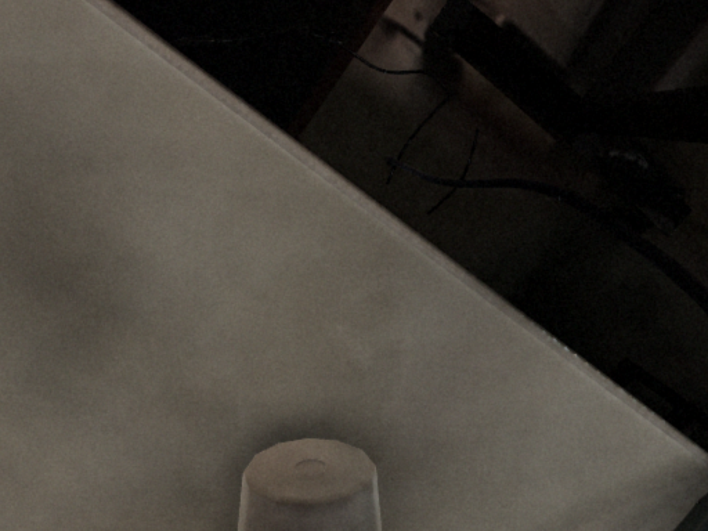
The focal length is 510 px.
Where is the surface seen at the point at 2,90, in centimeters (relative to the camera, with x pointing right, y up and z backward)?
(-8.7, 4.3, -12.7)

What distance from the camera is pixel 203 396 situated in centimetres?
15.8

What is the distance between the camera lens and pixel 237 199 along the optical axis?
0.143m

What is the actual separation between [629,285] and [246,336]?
1221 mm

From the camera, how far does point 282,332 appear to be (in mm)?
156

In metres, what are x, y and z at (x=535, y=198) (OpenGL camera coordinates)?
(0.376, 0.135, -1.089)

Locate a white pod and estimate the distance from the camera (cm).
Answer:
(292, 516), 12.0 cm

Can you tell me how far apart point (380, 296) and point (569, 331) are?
1155 mm

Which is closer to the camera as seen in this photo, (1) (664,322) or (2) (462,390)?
(2) (462,390)

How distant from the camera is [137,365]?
0.152m

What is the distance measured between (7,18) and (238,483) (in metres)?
0.147

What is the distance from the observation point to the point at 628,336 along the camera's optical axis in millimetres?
1222

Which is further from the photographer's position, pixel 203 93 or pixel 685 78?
pixel 685 78

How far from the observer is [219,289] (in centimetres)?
14.9

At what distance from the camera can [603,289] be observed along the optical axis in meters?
1.175

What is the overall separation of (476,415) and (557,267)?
1.049 meters

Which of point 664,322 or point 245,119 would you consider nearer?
point 245,119

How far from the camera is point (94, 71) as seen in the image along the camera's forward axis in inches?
5.08
